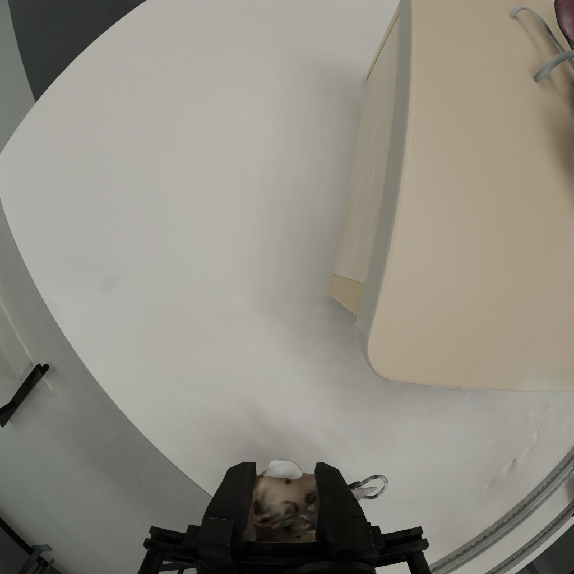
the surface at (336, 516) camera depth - 74 mm
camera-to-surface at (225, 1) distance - 127 mm
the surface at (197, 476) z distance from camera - 167 mm
